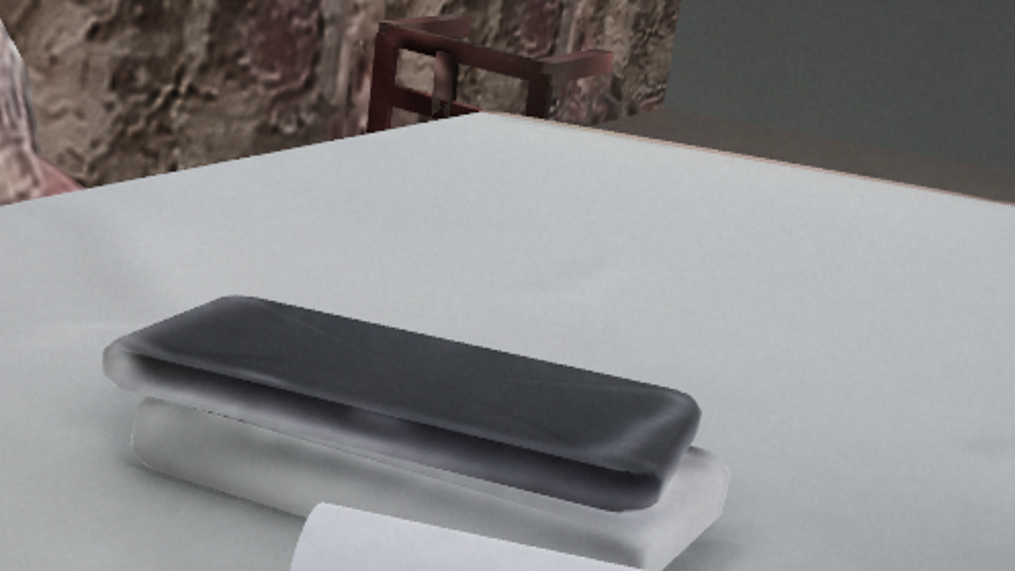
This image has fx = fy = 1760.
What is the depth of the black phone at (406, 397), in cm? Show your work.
Physical size ≈ 15.7 cm
Opposite edges: (126, 335), (683, 459)
Apparent size = √((683 − 126)² + (459 − 335)²) = 571 px
Distance = focal length × physical size / apparent size = 1760 × 15.7 / 571 = 48.4 cm
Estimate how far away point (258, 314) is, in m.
0.528
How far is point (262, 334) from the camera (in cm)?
50.8
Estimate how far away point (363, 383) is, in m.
0.475
